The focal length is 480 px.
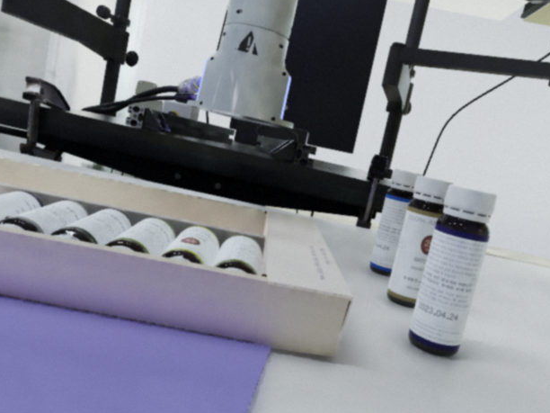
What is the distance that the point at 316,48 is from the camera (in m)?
1.923

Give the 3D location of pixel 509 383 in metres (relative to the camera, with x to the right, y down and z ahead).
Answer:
(0.102, 0.077, 0.208)

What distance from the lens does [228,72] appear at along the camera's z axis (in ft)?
2.526

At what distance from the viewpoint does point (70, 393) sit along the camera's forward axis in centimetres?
13.5

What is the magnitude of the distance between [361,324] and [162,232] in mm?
111

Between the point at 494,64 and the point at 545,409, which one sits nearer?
the point at 545,409

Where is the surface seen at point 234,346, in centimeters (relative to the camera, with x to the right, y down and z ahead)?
(-1.6, 5.4, 18.6)

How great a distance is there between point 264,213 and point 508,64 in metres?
0.551

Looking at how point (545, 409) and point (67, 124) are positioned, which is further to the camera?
point (67, 124)

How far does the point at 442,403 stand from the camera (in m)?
0.178

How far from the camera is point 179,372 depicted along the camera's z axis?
0.518 feet

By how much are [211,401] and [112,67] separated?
1055 mm

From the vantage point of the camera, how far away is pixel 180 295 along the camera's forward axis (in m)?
0.187

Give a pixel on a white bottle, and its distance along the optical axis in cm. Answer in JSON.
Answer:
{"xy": [446, 277], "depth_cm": 21.7}

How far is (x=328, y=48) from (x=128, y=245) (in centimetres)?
185.1

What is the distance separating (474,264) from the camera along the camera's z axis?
215 millimetres

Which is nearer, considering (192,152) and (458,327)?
(458,327)

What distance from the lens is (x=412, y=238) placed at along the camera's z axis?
283 millimetres
